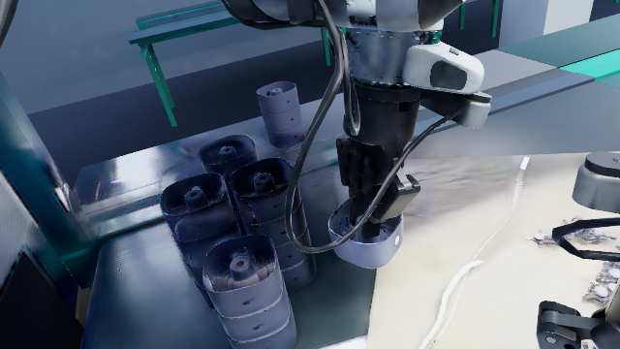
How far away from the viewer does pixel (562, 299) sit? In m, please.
0.446 m
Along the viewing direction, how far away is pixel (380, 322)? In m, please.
0.461 m
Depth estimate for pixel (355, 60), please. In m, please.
0.345 m
